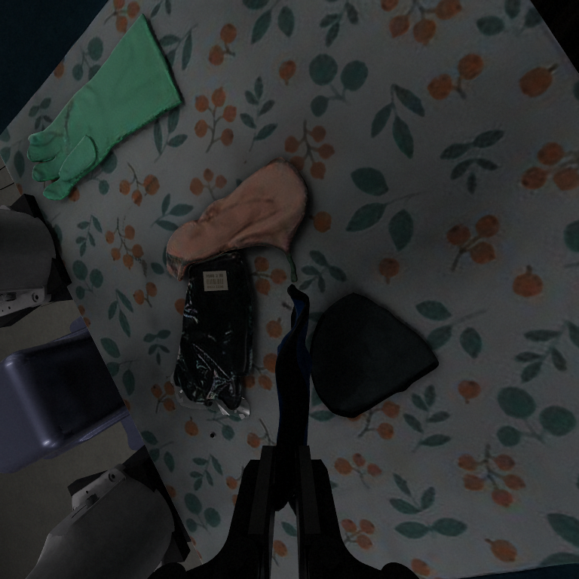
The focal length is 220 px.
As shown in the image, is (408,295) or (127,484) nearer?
(408,295)

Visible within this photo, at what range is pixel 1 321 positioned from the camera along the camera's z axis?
42.5 centimetres

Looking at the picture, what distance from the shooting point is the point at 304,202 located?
0.26 metres

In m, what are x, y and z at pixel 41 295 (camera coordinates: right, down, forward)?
(-0.430, 0.011, 0.386)

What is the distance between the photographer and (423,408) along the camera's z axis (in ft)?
0.86

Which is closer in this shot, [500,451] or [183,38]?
[500,451]

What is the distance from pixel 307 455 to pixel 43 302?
1.759 feet

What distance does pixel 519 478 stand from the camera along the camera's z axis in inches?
9.54

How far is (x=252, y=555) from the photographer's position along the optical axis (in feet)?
0.21

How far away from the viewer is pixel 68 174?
0.35 m

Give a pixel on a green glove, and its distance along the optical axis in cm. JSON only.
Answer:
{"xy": [148, 88], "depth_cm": 30.7}

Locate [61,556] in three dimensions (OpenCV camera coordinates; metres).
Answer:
(-0.292, 0.342, 0.284)

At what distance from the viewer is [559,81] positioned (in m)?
0.21

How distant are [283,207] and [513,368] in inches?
12.15

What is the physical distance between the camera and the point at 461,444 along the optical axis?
0.25 meters

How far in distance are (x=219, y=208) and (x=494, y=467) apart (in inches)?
17.59

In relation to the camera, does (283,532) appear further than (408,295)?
Yes

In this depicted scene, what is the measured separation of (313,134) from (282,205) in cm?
9.1
